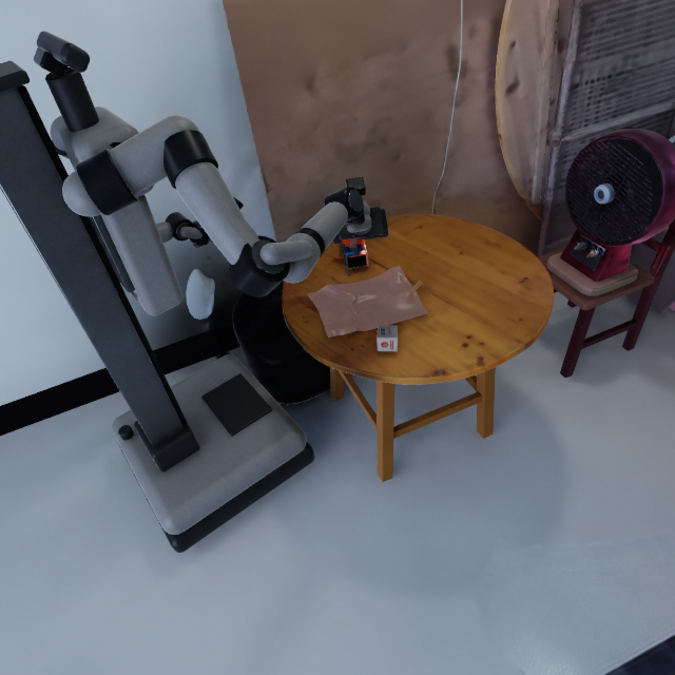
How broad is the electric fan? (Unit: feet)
1.0 feet

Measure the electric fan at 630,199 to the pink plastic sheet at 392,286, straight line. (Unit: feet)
2.2 feet

